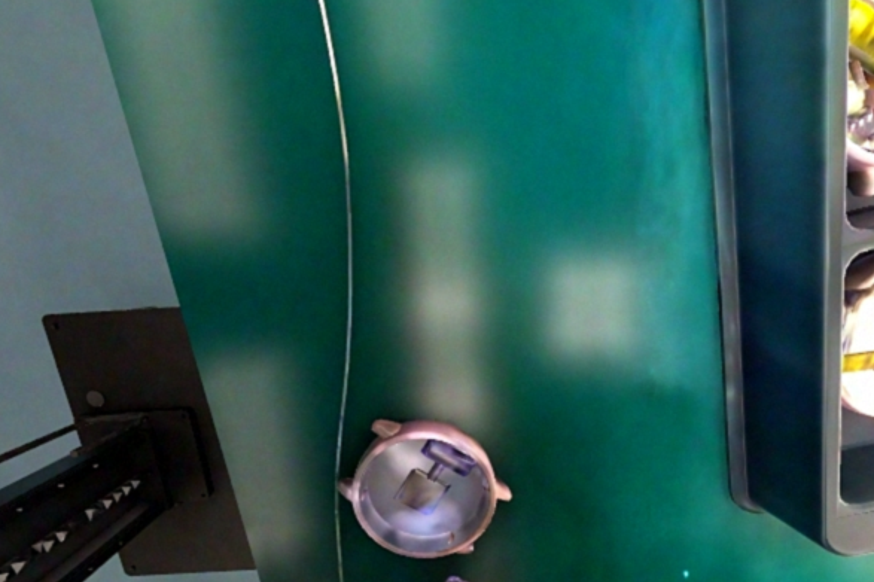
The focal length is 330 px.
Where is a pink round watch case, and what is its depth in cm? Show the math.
Pixel: (402, 493)
Edges: (367, 447), (482, 531)
Span in pixels = sqrt((482 - 367)^2 + (531 - 447)^2) = 142 px
Real span: about 4.3 cm
Distance = focal length * real span / span in pixels = 330 * 4.3 / 142 = 10.0 cm
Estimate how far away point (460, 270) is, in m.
0.09
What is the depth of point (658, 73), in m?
0.08
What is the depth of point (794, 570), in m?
0.12
